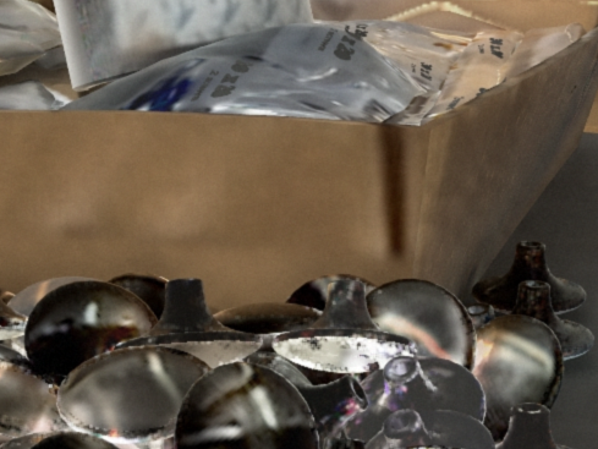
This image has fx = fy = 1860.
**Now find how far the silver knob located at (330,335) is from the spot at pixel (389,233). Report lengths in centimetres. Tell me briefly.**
~5.6cm

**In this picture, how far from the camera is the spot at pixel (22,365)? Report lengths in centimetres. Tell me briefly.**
Depth: 38.4cm.

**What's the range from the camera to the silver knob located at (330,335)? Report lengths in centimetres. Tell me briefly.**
Depth: 37.4cm.

